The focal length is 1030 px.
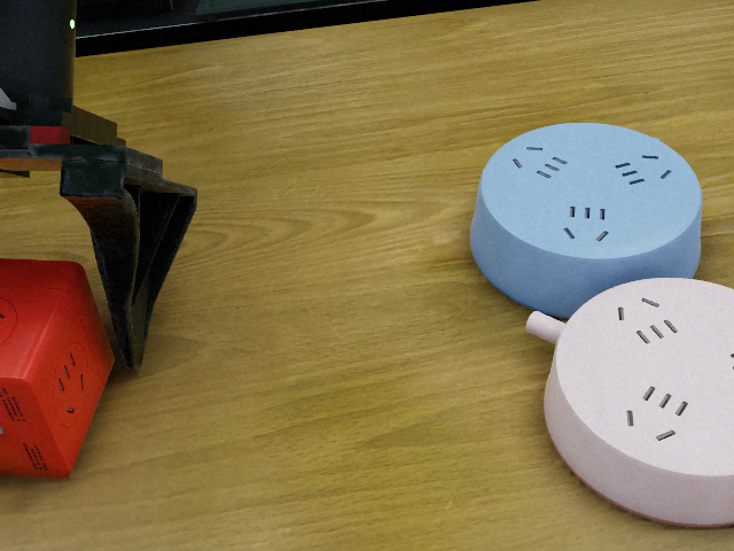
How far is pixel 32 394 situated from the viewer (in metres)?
0.365

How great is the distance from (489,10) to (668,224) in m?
0.253

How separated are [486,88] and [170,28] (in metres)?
0.211

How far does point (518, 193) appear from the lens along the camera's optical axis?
457mm

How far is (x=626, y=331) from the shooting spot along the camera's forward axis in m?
0.401

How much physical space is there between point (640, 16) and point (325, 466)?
370 mm

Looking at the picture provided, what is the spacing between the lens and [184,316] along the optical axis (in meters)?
0.462

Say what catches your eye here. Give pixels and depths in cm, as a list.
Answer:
- blue round socket (535, 243): 43.3 cm

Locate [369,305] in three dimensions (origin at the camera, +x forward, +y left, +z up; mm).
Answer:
(460, -1, -14)

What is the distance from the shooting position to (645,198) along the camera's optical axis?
0.450m

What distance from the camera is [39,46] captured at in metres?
0.375

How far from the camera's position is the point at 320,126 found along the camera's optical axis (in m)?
0.561

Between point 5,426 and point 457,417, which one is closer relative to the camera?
point 5,426

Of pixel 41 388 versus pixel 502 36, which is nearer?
pixel 41 388

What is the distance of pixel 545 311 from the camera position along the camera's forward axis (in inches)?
17.62

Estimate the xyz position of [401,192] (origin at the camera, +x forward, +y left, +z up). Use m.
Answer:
(0.517, -0.018, 0.042)

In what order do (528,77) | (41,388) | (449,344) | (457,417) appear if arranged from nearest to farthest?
(41,388) < (457,417) < (449,344) < (528,77)

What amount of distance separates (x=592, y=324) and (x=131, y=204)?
182 mm
